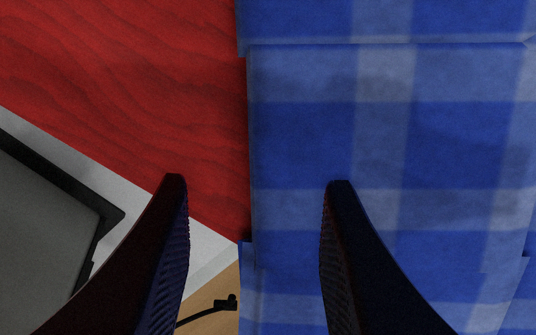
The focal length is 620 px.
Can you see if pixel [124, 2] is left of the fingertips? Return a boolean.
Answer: true
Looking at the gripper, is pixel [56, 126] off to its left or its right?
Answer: left
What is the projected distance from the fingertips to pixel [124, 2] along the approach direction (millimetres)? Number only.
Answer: 32
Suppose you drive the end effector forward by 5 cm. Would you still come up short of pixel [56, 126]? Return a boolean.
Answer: false
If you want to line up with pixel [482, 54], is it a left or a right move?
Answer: right
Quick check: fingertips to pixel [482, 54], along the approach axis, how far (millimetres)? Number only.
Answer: 25
